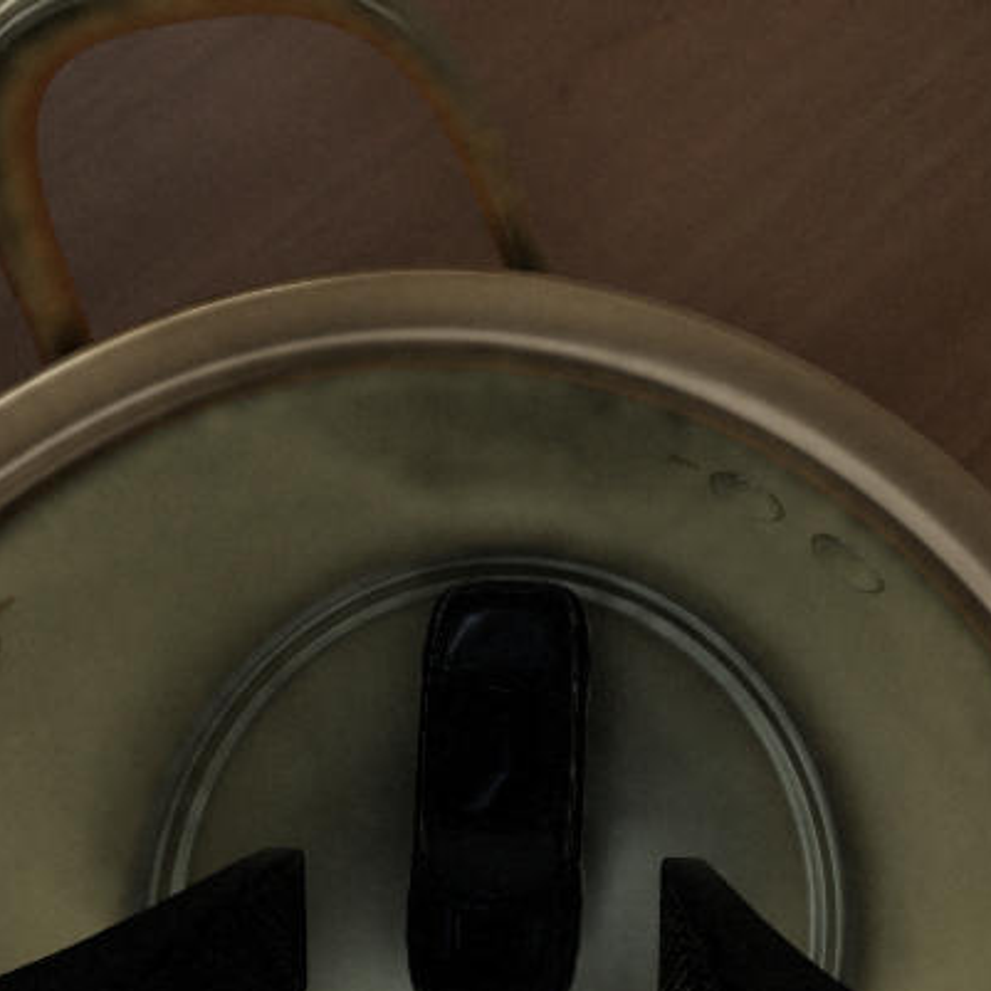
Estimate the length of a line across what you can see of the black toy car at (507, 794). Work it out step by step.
Actual size ≈ 2.7 cm
Opposite edges: (415, 791), (585, 797)
Size in the image = √((585 - 415)² + (797 - 791)²) = 170 px
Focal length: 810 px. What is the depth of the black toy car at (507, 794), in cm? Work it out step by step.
Depth = focal length × actual size / size in the image = 810 × 2.7 / 170 = 12.9 cm
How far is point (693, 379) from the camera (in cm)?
9.0
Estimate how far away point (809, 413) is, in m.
0.089
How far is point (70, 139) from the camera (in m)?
0.169
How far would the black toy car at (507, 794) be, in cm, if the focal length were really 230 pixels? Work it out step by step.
Depth = focal length × actual size / size in the image = 230 × 2.7 / 170 = 3.7 cm
